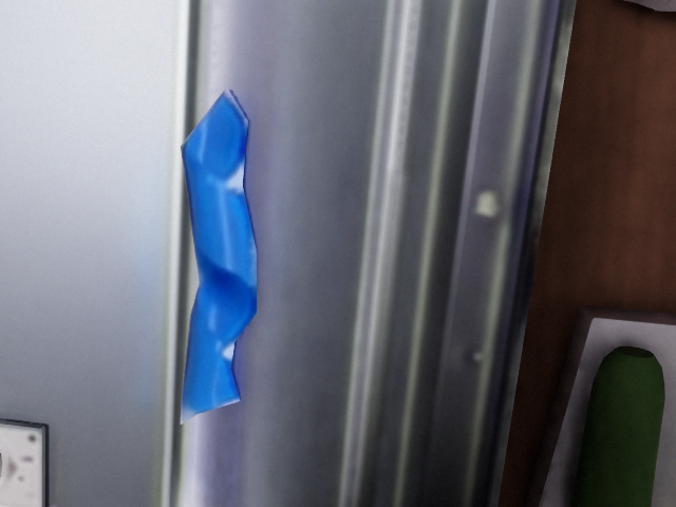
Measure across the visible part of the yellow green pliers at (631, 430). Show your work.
Physical size ≈ 1.7 cm
Endpoints: (585, 424), (659, 434)
Size in the image = √((659 - 585)² + (434 - 424)²) = 75 px
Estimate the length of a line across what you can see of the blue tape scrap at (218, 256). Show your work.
Physical size ≈ 5.3 cm
Endpoints: (218, 98), (218, 407)
Size in the image = 407 - 98 = 309 px
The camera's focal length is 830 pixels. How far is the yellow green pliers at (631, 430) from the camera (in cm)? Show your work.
Distance = focal length × physical size / size in the image = 830 × 1.7 / 75 = 18.8 cm
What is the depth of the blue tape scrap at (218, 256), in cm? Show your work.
Distance = focal length × physical size / size in the image = 830 × 5.3 / 309 = 14.2 cm
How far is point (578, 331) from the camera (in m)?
0.219
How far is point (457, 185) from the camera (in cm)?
11.0
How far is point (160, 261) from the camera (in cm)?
14.5
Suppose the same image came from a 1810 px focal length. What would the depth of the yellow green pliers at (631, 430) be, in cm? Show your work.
Distance = focal length × physical size / size in the image = 1810 × 1.7 / 75 = 41.0 cm
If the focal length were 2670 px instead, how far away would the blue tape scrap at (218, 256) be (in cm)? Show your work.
Distance = focal length × physical size / size in the image = 2670 × 5.3 / 309 = 45.8 cm
